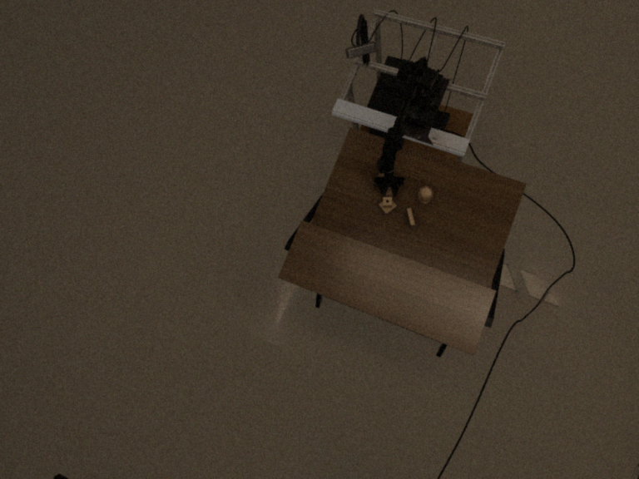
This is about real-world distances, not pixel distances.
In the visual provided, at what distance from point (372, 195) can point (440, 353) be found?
0.93 meters

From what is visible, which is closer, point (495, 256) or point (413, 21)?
point (495, 256)

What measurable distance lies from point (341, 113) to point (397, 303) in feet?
2.43

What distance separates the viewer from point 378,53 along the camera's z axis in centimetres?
206.8

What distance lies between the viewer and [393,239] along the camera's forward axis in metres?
1.62

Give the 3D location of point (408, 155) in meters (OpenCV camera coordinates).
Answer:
(0.312, -0.295, 1.673)

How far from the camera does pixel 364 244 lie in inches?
58.93

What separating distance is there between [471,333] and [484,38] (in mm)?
1069

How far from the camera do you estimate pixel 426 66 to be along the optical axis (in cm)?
132.2

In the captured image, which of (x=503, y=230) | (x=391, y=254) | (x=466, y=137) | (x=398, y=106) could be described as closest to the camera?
(x=391, y=254)

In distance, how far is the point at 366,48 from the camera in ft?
4.57

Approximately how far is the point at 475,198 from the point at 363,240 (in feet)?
1.32

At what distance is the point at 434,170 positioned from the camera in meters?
1.65

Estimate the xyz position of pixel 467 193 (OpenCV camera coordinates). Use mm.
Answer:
(498, -156, 1616)

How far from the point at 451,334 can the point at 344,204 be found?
56.7 cm

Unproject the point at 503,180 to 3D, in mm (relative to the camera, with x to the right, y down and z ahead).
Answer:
(618, -197, 1606)

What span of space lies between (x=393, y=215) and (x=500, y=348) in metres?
0.96

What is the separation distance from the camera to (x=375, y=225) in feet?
5.38

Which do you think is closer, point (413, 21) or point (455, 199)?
point (455, 199)

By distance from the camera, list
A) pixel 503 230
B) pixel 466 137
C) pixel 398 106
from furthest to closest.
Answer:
pixel 398 106 → pixel 466 137 → pixel 503 230

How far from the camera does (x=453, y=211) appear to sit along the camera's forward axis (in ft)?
5.28

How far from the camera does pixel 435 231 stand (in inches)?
63.21

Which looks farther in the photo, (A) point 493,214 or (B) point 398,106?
(B) point 398,106
